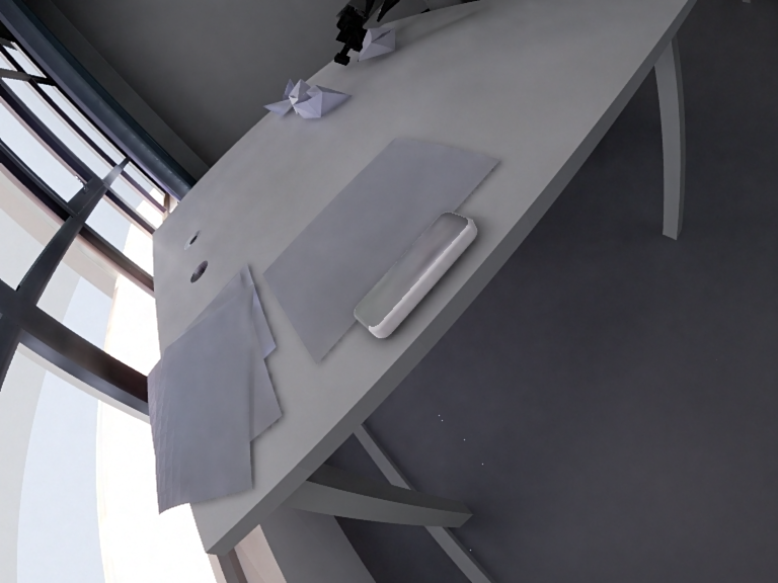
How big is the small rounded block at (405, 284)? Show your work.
Physical size ≈ 13.3 cm
Edges: (366, 327), (466, 217)
Size in pixels = sqrt((466 - 366)^2 + (327 - 217)^2) = 149 px
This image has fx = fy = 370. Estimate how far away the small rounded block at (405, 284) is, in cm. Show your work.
Depth = focal length * physical size / size in pixels = 370 * 13.3 / 149 = 33.0 cm
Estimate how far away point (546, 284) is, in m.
1.084
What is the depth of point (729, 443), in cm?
55.6
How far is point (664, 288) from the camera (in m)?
0.858
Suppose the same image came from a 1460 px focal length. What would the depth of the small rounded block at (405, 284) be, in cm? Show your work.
Depth = focal length * physical size / size in pixels = 1460 * 13.3 / 149 = 130.3 cm
